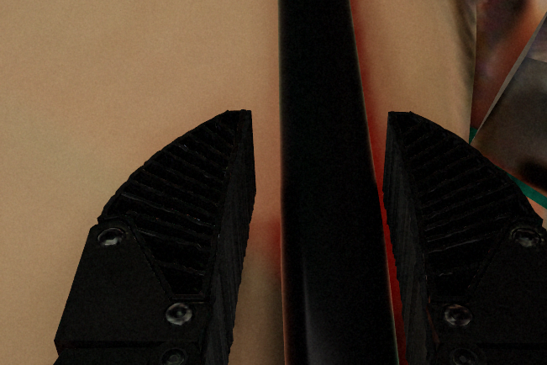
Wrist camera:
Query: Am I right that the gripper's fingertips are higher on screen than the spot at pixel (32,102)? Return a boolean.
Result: false
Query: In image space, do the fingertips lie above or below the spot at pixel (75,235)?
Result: above
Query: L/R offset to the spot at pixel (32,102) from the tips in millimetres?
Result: left by 88
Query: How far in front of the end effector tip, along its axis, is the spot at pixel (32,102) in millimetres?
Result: 39
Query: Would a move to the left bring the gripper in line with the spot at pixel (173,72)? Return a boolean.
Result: true
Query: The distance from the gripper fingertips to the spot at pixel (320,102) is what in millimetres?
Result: 18
